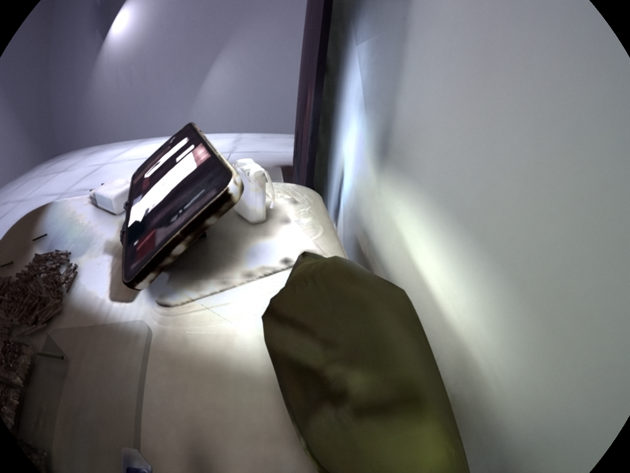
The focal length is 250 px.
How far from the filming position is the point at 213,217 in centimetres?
9.9

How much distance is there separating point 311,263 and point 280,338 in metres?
0.044

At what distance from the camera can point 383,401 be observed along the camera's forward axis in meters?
0.060

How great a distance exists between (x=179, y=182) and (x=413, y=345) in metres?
0.137

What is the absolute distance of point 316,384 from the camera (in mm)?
70

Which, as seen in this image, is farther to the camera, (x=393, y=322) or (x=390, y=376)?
(x=393, y=322)

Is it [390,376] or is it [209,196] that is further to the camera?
[209,196]

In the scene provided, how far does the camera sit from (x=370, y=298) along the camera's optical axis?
97 mm

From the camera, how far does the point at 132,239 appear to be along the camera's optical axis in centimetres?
11.1

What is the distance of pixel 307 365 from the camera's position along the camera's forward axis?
2.99 inches

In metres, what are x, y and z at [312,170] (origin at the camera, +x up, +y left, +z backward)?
(0.086, 0.003, -0.318)

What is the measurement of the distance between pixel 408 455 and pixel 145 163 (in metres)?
0.261

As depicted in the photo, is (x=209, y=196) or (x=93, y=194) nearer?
(x=209, y=196)

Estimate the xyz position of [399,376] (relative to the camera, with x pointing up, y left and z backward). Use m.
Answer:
(-0.044, -0.026, -0.066)

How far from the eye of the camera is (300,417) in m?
0.068

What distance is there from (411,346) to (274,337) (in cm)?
4.9

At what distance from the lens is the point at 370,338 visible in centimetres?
7.9
